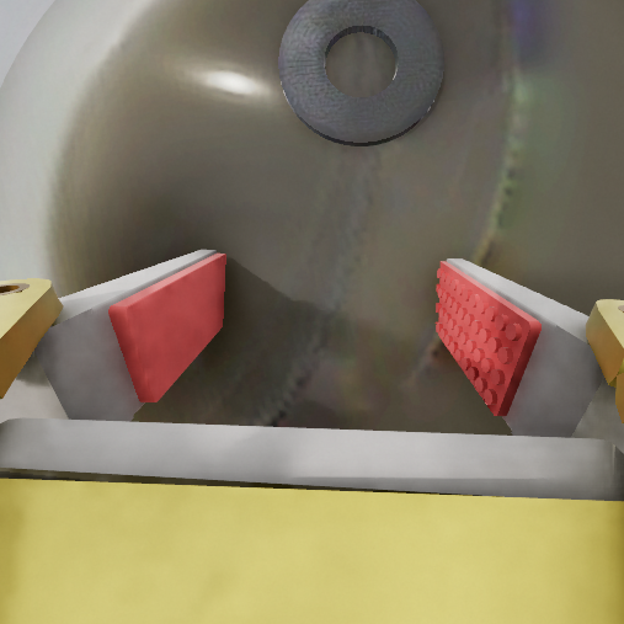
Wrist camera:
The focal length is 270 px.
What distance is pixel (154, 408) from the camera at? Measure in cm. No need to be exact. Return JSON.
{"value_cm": 9}
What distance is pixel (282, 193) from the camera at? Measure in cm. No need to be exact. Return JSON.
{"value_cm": 9}
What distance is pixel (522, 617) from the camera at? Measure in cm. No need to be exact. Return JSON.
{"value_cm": 1}
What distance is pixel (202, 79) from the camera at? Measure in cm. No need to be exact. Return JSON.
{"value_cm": 9}
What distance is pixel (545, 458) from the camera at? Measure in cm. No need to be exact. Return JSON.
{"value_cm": 2}
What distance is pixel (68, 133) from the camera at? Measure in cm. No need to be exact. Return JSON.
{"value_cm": 10}
